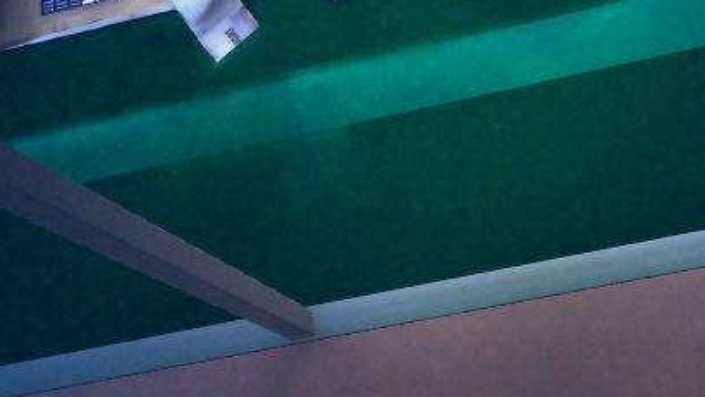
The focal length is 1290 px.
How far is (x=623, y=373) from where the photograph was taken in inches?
60.20

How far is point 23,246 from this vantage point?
1.806 metres

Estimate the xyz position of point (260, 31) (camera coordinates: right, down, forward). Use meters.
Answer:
(-0.127, -0.230, 1.786)

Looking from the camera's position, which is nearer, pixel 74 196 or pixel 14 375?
pixel 74 196

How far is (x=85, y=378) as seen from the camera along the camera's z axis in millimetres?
1728

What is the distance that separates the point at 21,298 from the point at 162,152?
0.901ft

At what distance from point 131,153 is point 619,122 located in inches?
26.24

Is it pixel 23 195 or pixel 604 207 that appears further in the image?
pixel 604 207

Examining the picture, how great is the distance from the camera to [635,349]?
1.532 m

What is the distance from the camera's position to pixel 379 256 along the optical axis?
1.653 meters

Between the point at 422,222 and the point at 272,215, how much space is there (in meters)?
0.204

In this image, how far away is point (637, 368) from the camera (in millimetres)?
1526

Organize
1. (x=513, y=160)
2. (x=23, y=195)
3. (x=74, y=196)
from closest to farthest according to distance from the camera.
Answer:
(x=23, y=195)
(x=74, y=196)
(x=513, y=160)

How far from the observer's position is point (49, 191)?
1037 mm

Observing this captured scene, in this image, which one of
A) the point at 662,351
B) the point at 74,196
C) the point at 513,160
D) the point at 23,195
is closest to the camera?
the point at 23,195

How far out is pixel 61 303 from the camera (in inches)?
69.55

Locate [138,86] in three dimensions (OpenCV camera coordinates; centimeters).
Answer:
(-29.8, -15.6, 181.9)

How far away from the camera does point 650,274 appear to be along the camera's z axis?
154.8 cm

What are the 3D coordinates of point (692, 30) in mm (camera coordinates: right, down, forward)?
(428, -213, 1610)

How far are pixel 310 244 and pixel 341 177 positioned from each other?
0.097 metres

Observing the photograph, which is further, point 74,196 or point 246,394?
point 246,394

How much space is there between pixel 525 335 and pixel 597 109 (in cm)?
30.1

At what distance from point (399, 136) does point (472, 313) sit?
25.5 cm
